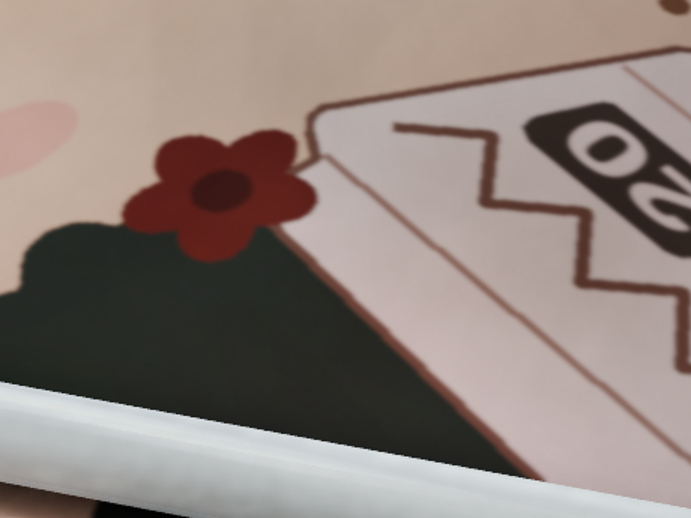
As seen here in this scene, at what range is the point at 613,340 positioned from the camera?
62.8 cm

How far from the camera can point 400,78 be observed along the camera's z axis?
66.8 cm

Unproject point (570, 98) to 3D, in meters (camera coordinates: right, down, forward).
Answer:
(0.034, -0.025, 0.665)

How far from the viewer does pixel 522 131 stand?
0.660 metres

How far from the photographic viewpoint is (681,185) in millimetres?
651

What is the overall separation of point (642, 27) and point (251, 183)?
69mm

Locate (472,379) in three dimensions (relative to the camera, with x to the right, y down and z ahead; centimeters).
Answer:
(1.8, 1.7, 62.3)

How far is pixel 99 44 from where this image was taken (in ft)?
2.214

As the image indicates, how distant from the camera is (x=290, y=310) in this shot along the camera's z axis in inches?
24.93

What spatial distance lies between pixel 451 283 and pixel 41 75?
7.8cm

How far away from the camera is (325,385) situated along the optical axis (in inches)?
24.50

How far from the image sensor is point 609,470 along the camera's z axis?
61.0cm

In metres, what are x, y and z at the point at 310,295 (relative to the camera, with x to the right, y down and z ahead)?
(-0.005, 0.005, 0.635)

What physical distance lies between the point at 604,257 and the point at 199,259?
0.196 ft

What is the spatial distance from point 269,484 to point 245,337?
4.2 centimetres

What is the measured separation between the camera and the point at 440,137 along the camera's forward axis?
2.162ft
